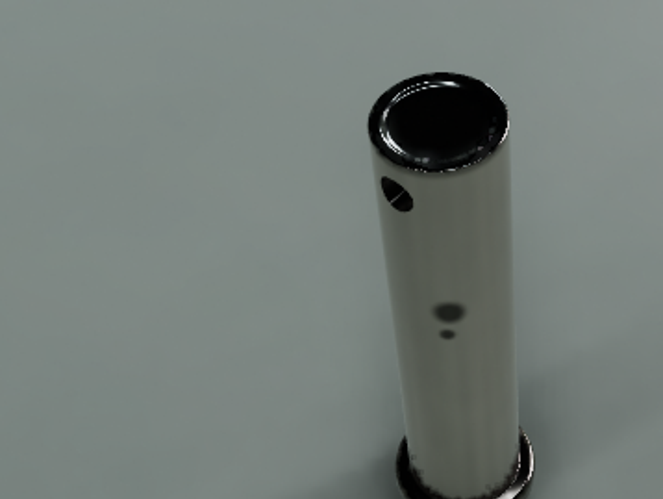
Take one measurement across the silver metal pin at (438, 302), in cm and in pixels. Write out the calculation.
Real span ≈ 1.3 cm
Edge pixels: (390, 306), (514, 297)
Span in pixels = sqrt((514 - 390)^2 + (306 - 297)^2) = 124 px
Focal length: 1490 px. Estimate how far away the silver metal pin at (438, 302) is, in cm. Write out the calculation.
Distance from the camera = focal length * real span / span in pixels = 1490 * 1.3 / 124 = 15.6 cm
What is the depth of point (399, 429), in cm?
19.7
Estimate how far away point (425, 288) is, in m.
0.15
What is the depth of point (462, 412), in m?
0.17
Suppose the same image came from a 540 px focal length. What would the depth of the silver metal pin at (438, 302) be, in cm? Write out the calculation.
Distance from the camera = focal length * real span / span in pixels = 540 * 1.3 / 124 = 5.7 cm
